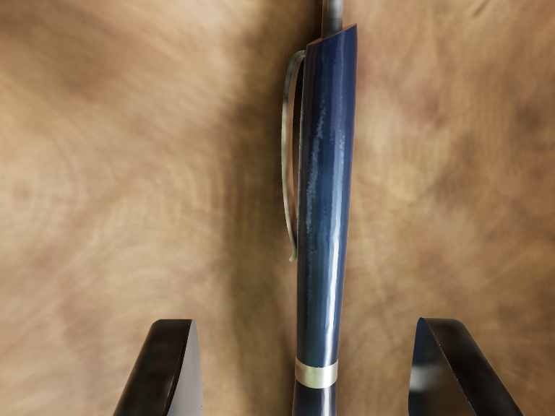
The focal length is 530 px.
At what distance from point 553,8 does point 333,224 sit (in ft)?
0.199

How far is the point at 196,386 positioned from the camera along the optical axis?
0.281ft

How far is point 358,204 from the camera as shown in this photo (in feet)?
0.427

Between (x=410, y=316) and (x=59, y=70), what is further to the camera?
(x=410, y=316)

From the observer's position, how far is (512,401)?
0.065 m

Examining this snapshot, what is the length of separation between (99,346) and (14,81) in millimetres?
67

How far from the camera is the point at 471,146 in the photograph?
0.120m

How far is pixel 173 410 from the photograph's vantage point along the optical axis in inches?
2.64

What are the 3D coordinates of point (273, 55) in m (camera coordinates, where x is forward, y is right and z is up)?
(0.115, -0.001, 0.033)

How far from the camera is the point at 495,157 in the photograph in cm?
11.9

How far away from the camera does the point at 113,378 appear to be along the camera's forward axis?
13.7 centimetres

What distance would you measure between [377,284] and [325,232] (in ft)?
0.099

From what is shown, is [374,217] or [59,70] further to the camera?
[374,217]

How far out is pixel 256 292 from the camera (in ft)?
0.456

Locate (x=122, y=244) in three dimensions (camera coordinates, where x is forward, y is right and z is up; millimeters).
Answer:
(128, -38, -9)

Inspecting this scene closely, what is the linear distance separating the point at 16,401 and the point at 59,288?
0.030 meters
